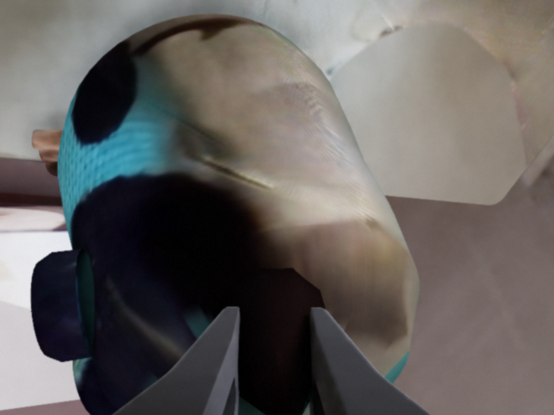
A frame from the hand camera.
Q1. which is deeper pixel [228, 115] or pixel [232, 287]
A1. Pixel [228, 115]

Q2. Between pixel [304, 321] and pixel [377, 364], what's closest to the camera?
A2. Pixel [304, 321]

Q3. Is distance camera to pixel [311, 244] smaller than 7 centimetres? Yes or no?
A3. No

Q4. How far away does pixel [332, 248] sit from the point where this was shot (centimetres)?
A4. 12.9 centimetres

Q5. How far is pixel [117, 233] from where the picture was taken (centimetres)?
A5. 14.0 centimetres

